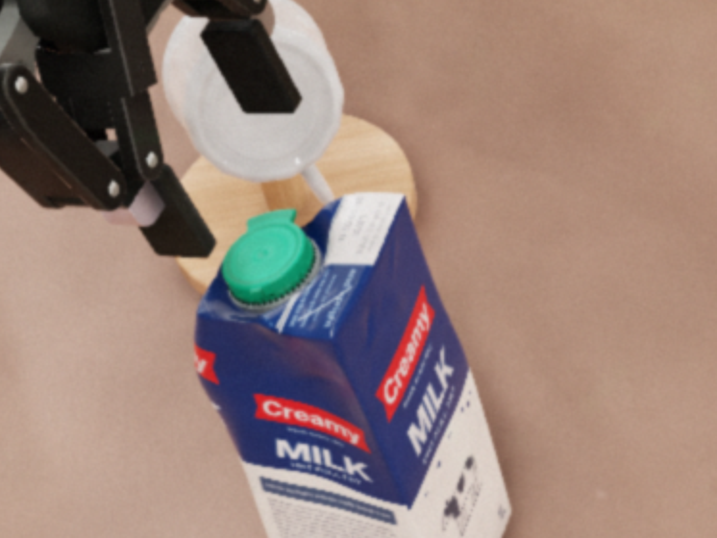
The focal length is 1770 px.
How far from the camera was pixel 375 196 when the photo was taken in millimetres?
601

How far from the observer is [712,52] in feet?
2.96

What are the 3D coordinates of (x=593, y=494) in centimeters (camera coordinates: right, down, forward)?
(9.8, 9.5, 74.7)

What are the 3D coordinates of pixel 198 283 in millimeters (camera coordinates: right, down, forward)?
(-77, 7, 855)

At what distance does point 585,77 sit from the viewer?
91.1 cm

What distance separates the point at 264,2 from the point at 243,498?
284mm

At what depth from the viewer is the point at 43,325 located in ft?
2.87

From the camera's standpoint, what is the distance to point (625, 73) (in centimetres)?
90.6

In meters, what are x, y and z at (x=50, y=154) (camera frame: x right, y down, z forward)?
(-0.085, -0.032, 0.488)

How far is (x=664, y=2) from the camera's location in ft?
3.07

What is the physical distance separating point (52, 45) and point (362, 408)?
0.16 metres

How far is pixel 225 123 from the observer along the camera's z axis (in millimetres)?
715

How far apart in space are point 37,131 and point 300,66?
243 mm

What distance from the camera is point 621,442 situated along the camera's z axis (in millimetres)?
761

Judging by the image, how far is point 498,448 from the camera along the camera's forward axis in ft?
2.53

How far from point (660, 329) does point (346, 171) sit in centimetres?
18.0
